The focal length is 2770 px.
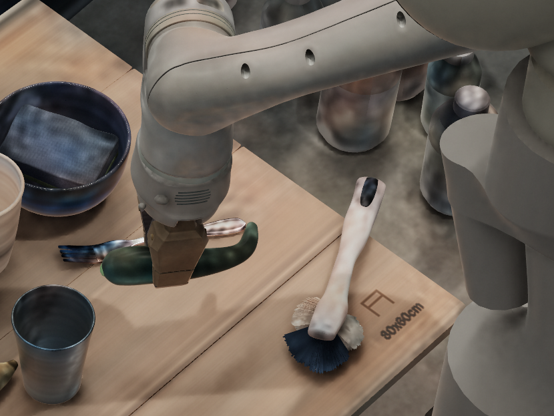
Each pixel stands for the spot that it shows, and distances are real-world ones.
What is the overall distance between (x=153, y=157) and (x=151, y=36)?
0.118 meters

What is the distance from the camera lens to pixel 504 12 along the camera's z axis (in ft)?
5.406

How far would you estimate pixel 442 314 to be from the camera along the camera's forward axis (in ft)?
8.745

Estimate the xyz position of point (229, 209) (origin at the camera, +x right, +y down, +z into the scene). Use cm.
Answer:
(-4.6, 0.1, 273.1)

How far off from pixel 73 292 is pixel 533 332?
0.738 m

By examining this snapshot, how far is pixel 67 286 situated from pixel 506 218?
81.3cm

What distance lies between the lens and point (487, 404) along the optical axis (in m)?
1.917

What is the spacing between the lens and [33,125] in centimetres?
269.9

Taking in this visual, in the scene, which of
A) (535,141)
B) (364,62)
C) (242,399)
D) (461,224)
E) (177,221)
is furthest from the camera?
(242,399)

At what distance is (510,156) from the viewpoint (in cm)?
175.1

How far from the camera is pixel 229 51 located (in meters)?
2.271

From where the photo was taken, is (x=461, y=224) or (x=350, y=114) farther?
(x=350, y=114)

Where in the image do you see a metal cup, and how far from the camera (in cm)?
(41, 331), 256.2 cm

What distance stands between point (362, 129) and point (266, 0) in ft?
0.651

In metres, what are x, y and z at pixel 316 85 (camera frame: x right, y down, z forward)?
(0.033, -0.100, 2.274)

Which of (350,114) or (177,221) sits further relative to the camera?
(350,114)

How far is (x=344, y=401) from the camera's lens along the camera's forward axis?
2590mm

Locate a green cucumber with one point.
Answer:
(131, 270)

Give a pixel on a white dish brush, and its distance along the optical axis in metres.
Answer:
[323,331], 2.590 metres

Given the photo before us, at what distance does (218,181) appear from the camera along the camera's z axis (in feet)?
7.866
